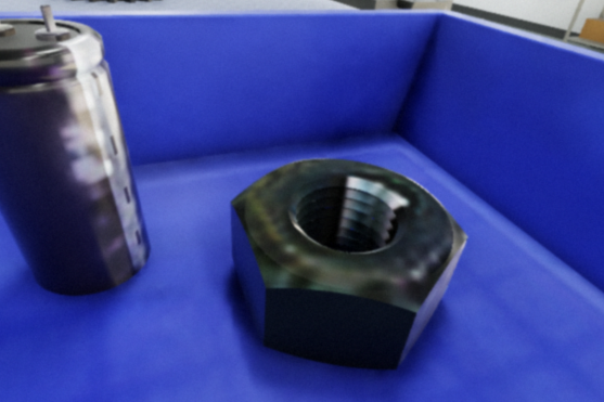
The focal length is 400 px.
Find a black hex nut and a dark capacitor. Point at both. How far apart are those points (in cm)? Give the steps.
Black hex nut: pixel (364, 199), depth: about 9.7 cm
Dark capacitor: pixel (45, 104), depth: about 6.3 cm
Gap across the image: about 5.9 cm
Depth gap = 9.7 - 6.3 = 3.4 cm
Straight-line distance = sqrt(gap across the image^2 + depth gap^2) = sqrt(5.9^2 + 3.4^2) = 6.8 cm
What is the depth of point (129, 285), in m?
0.09
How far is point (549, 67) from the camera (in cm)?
11.5
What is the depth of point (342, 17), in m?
0.14
